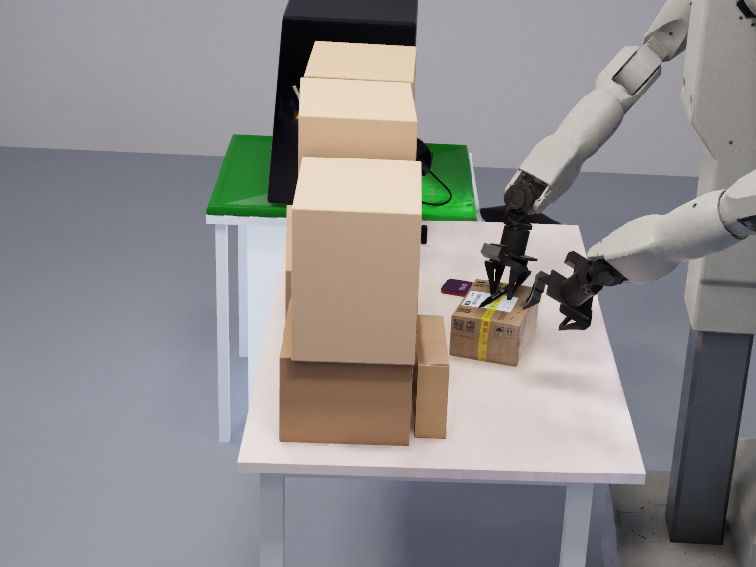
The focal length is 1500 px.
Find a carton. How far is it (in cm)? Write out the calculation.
Location: (344, 296)
Edge pixels: (352, 363), (359, 158)
Size in the image = √((359 - 352)² + (363 - 158)²) = 205 px
Actual size ≈ 39.6 cm
Depth = focal length · actual size / size in the image = 1500 · 39.6 / 205 = 289.8 cm
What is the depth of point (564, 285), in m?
2.917
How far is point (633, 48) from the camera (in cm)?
338.6
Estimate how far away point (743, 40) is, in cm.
291.4
